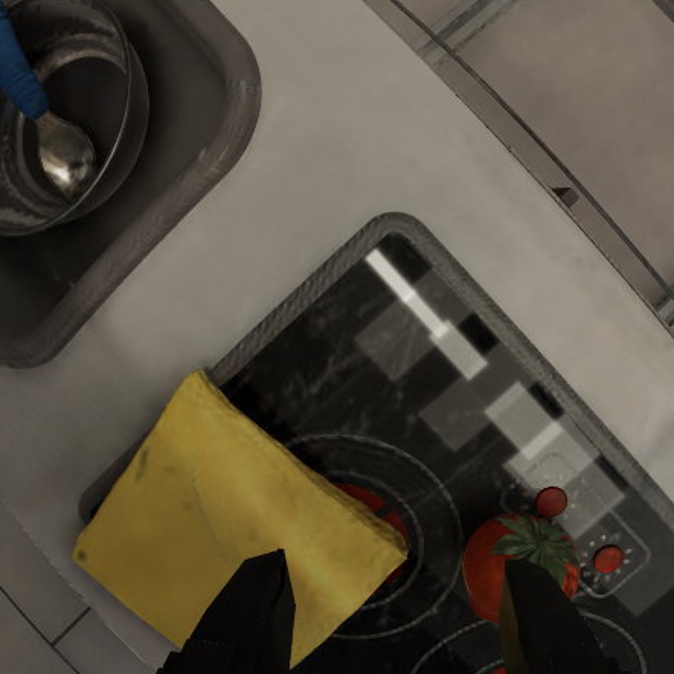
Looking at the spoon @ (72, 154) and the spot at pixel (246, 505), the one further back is the spoon @ (72, 154).
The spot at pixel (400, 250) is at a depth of 19.9 cm.
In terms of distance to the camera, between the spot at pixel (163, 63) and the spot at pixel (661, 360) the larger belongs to the spot at pixel (163, 63).
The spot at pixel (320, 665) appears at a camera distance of 22.6 cm.
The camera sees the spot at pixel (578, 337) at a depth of 19.7 cm.
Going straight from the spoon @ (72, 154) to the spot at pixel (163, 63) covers 6.5 cm.
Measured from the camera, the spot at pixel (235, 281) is 21.4 cm away.
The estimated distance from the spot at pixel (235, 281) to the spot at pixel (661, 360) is 16.0 cm.
